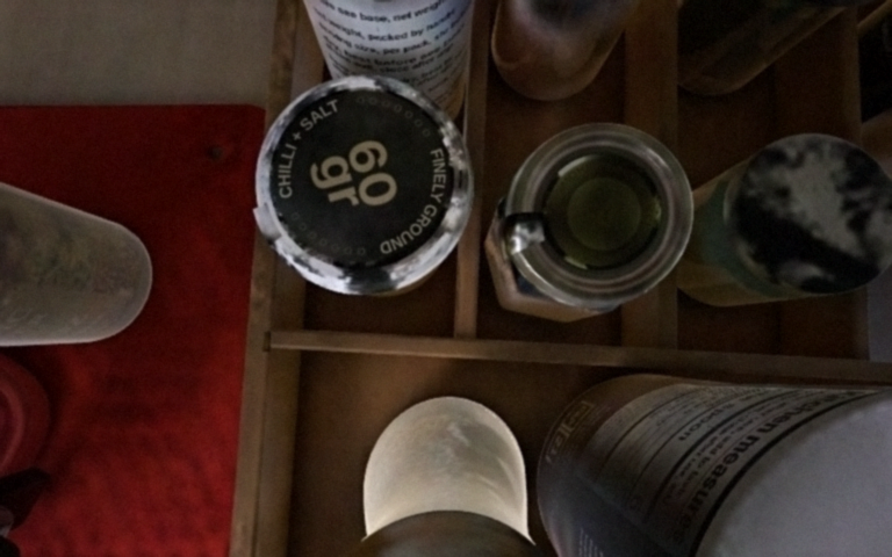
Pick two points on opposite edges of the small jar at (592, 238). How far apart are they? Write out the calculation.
Actual span ≈ 4.9 cm
Edges: (564, 131), (611, 310)
Span in pixels = √((611 - 564)² + (310 - 131)²) = 185 px
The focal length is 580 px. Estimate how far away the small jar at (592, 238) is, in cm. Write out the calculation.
Distance = focal length × actual span / span in pixels = 580 × 4.9 / 185 = 15.4 cm
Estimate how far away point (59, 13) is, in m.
0.25
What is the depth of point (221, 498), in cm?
22.2
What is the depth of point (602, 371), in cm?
22.3
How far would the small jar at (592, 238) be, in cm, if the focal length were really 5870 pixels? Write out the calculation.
Distance = focal length × actual span / span in pixels = 5870 × 4.9 / 185 = 155.5 cm
